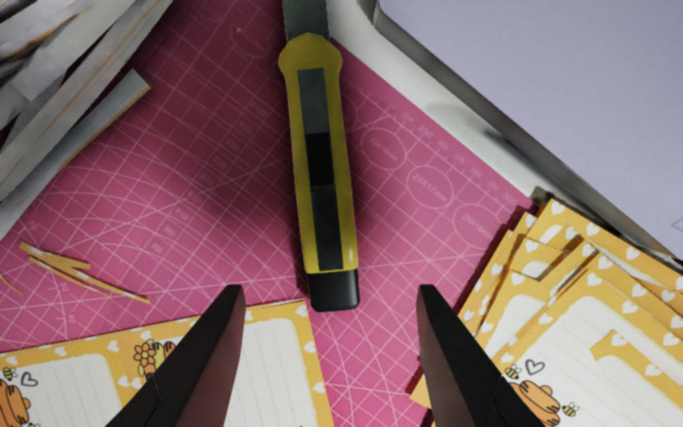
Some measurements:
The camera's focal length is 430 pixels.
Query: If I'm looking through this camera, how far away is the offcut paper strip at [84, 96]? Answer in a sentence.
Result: The depth of the offcut paper strip at [84, 96] is 18.2 centimetres.
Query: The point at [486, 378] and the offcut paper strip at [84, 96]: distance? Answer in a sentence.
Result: The straight-line distance between the point at [486, 378] and the offcut paper strip at [84, 96] is 18.8 centimetres.
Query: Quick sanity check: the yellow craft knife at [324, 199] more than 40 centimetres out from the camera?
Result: Nope.
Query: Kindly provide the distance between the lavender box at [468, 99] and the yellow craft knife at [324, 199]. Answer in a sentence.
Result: The vector from the lavender box at [468, 99] to the yellow craft knife at [324, 199] has a length of 7.5 centimetres.
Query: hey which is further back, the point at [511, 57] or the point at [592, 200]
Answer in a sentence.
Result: Ranking the point at [511, 57] and the point at [592, 200] by depth, the farther comes out as the point at [592, 200].
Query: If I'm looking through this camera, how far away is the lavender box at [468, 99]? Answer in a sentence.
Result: The camera is separated from the lavender box at [468, 99] by 18.2 centimetres.
